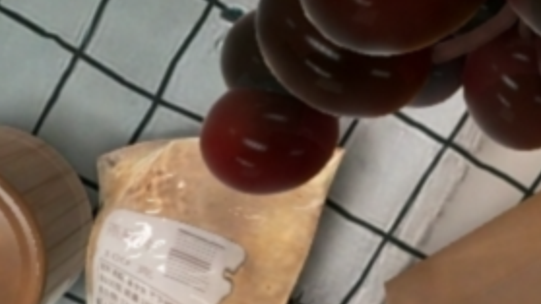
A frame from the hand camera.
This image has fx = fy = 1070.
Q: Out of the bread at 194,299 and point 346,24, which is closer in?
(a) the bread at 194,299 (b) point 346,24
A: b
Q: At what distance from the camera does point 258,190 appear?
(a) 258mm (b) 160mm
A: b
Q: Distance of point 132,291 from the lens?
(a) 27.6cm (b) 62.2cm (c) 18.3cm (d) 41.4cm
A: d
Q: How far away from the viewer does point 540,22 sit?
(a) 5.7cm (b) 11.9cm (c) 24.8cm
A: b
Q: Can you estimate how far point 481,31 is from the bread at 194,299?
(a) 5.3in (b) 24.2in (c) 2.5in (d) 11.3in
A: d
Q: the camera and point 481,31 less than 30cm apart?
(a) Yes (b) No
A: a
